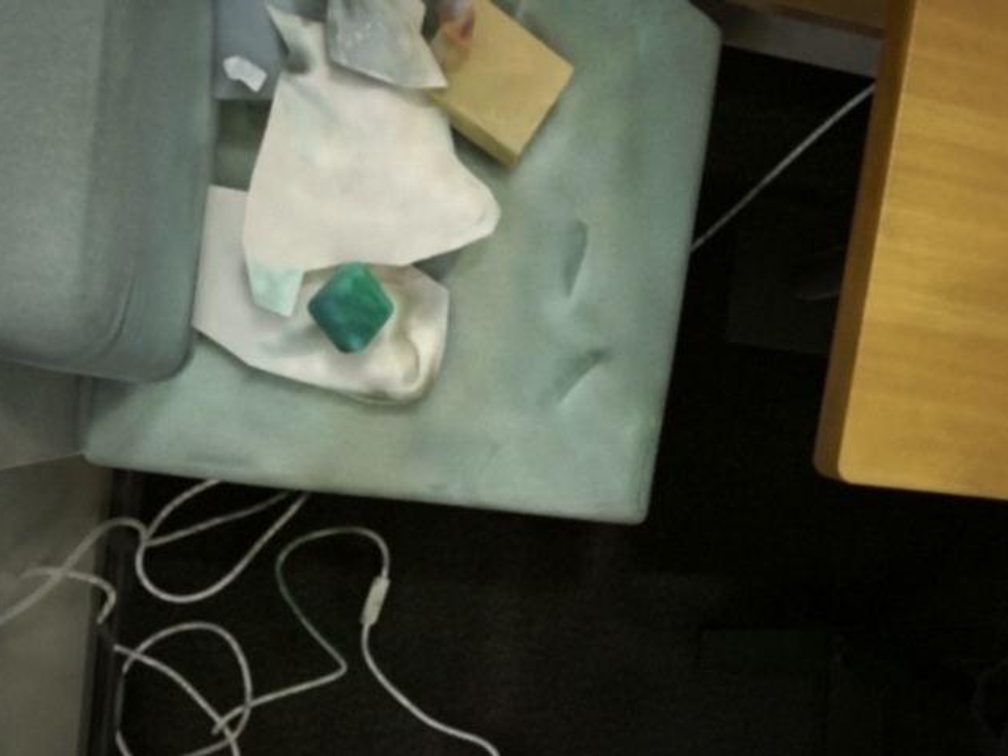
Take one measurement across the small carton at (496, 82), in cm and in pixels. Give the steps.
Physical size ≈ 11.7 cm
Opposite edges: (434, 36), (543, 118)
Size in pixels = √((543 - 434)² + (118 - 36)²) = 136 px
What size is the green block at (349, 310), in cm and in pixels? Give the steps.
Physical size ≈ 6.1 cm
Opposite edges: (323, 332), (380, 285)
Size in pixels = √((380 - 323)² + (332 - 285)²) = 74 px
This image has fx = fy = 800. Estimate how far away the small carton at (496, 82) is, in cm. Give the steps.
Distance from the camera = focal length × physical size / size in pixels = 800 × 11.7 / 136 = 68.8 cm
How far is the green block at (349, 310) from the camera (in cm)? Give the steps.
Distance from the camera = focal length × physical size / size in pixels = 800 × 6.1 / 74 = 65.9 cm
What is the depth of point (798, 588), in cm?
139.3
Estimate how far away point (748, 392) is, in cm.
134.5
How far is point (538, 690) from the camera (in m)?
1.321
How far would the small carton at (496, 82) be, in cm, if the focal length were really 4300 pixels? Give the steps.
Distance from the camera = focal length × physical size / size in pixels = 4300 × 11.7 / 136 = 369.9 cm
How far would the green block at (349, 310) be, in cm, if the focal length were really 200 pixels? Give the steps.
Distance from the camera = focal length × physical size / size in pixels = 200 × 6.1 / 74 = 16.5 cm
